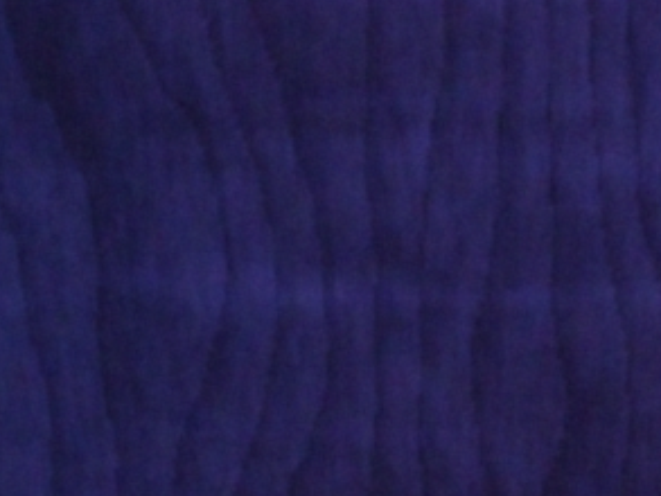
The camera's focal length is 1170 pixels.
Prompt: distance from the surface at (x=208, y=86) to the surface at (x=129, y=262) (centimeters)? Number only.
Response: 1.5

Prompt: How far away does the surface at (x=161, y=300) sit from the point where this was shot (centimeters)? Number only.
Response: 8.9

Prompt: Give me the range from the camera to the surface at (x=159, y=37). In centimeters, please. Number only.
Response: 8.0

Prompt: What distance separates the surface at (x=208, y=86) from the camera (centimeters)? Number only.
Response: 8.1

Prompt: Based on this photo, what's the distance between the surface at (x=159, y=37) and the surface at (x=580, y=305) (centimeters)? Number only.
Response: 3.6

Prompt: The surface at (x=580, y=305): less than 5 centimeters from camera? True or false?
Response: false

